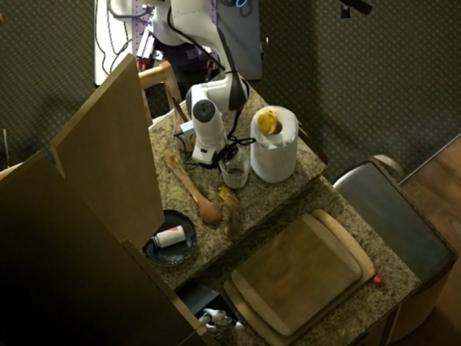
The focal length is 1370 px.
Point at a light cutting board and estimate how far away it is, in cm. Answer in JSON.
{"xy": [325, 221], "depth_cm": 453.9}
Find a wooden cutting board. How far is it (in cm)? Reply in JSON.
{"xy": [284, 293], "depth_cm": 443.0}
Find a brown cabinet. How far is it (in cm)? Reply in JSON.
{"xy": [137, 257], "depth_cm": 281.6}
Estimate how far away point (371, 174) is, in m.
4.827
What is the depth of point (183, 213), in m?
4.381
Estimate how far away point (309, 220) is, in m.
4.523
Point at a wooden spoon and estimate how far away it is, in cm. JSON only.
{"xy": [209, 215], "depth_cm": 444.1}
